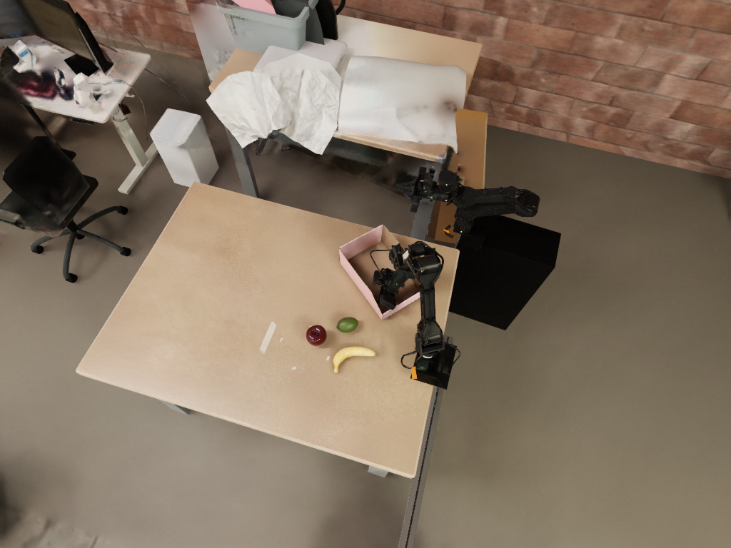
Query: is the spot at pixel [435, 186] closer than 8.8 feet to the camera
Result: yes
Query: Find the distance between the yellow banana at [365, 350] and the camera. Round it. Don't use digits.
Result: five feet
Query: distance from camera to the spot at pixel [510, 207]? Round it. Don't use digits.
Result: six feet
Query: Please tell me the depth of the spot at pixel [185, 305] as seen from the camera. Round it. Don't use digits.
Result: six feet
Query: If you stretched a string from the spot at pixel [335, 388] straight to the spot at pixel [435, 186], how long would it be? Round it. Don't use digits.
Result: three feet
Query: Quick sanity check: the spot at pixel [373, 402] more than 8.9 feet out from the camera?
Result: no
